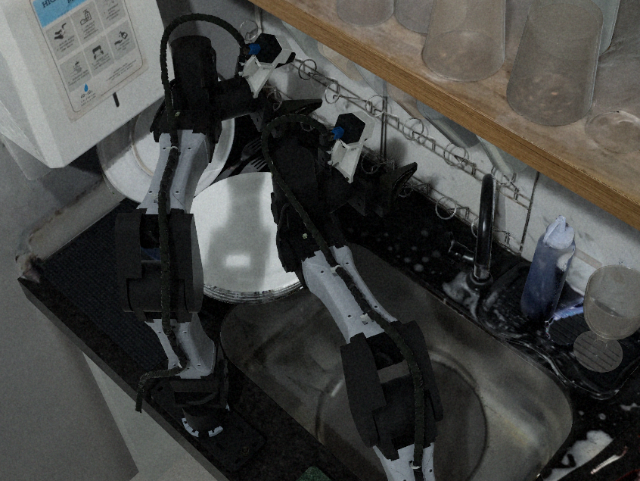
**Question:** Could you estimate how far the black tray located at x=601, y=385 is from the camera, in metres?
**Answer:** 1.40 meters

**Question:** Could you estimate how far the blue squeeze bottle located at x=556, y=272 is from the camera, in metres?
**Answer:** 1.37 meters

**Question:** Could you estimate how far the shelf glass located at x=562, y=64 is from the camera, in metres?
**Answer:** 0.89 meters

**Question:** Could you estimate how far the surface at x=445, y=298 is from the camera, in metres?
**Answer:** 1.52 meters

